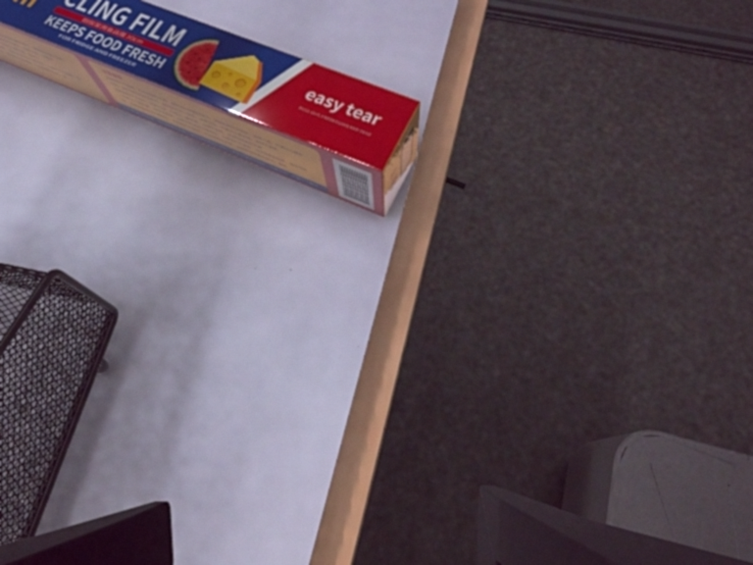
Prompt: Current distance from fingertips to the black wire mesh basket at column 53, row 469, in centimetres? Number only.
Response: 23.6

Prompt: So is the point at column 25, row 247 left of the fingers, or right of them?
Response: left

Prompt: I need to center on the point at column 234, row 234. Shift left or right?
Response: left

Prompt: How far vertically does the point at column 234, row 234 sit from the gripper's forward line, in the gripper's own frame, in centimetres?
Response: up by 4.2

